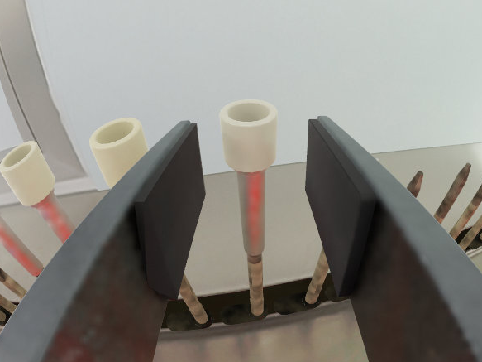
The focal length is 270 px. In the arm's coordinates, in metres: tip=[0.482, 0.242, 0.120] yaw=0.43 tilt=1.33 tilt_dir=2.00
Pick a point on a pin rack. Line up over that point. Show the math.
Pin rack: at (478, 241)
Going straight down, the gripper lands at: (259, 322)
Offset right in the image ≈ 0.289 m
Offset up in the image ≈ 0.062 m
Image right, in the arm's axes = (cos(yaw), sin(yaw)) = (cos(0.43), sin(0.43)) = (0.909, 0.417)
Image up, in the arm's axes = (-sin(yaw), cos(yaw)) = (-0.417, 0.909)
Move = offset right * image right + offset up * image up = 0.289 * (0.909, 0.417) + 0.062 * (-0.417, 0.909) = (0.237, 0.177) m
New position = tip + move = (0.482, 0.242) + (0.237, 0.177) = (0.719, 0.419) m
Distance to move = sqrt(0.237^2 + 0.177^2) = 0.296 m
Lined up already (within 0.02 m)? 0.296 >= 0.02, so no
